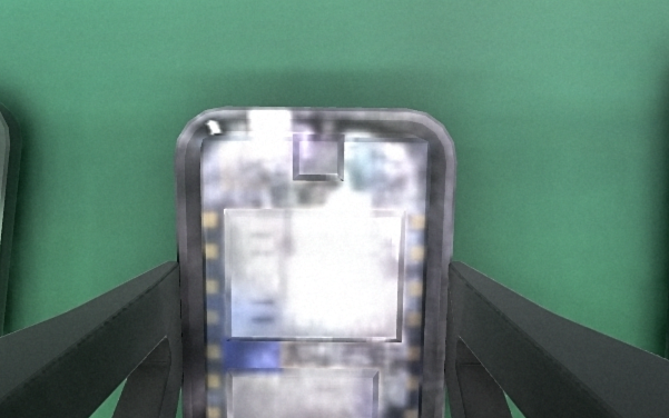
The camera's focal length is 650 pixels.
Seen from the camera, the spot at pixel (395, 231) lies at a depth of 11.0 cm.
From where the picture was taken, the spot at pixel (476, 31) is about 14.0 cm away.
Comparing the spot at pixel (529, 250) with the spot at pixel (226, 260), the object at greater depth is the spot at pixel (529, 250).
The photo places the spot at pixel (369, 93) at a depth of 14.2 cm.
The camera depth at the spot at pixel (9, 305) is 14.8 cm.
From the spot at pixel (492, 287) to the spot at pixel (395, 231) it is 2.2 cm.
